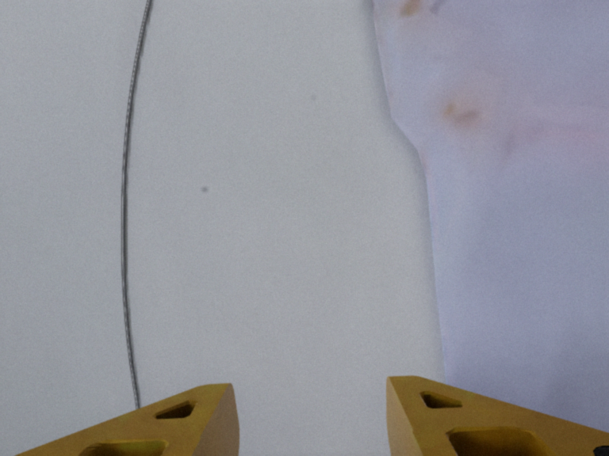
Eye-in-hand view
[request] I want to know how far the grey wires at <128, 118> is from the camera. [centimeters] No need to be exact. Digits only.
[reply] 16
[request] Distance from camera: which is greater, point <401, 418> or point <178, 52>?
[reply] point <178, 52>
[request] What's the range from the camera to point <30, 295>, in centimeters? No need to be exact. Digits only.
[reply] 17
